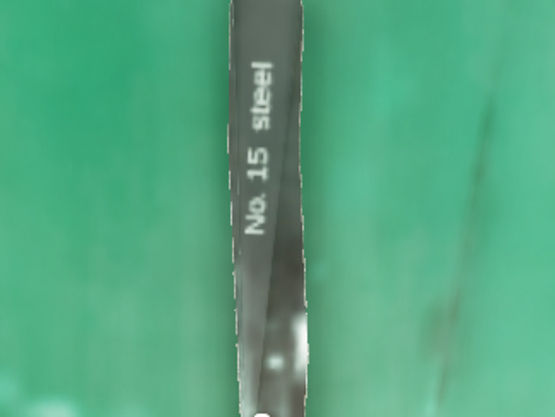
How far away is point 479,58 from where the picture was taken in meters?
0.117

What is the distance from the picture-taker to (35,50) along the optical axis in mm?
115

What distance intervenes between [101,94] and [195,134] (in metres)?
0.015

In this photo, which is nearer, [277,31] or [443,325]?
[277,31]

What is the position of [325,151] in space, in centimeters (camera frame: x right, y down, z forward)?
(0.8, -0.9, 12.2)

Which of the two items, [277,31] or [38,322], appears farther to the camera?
[38,322]

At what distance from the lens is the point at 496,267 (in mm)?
131

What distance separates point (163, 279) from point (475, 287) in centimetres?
5.4

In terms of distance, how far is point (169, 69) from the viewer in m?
0.116

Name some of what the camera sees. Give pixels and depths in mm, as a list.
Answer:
- black tweezers (257, 96): 115 mm

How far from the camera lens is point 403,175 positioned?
124 mm

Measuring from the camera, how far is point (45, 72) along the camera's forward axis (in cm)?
11.6

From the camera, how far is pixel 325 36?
0.378 ft

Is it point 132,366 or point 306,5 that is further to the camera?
point 132,366

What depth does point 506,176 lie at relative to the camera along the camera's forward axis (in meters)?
0.125

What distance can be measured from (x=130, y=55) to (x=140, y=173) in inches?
0.74

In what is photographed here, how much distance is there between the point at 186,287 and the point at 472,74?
0.192ft

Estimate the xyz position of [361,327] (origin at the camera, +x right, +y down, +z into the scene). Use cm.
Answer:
(1.5, 2.1, 13.5)
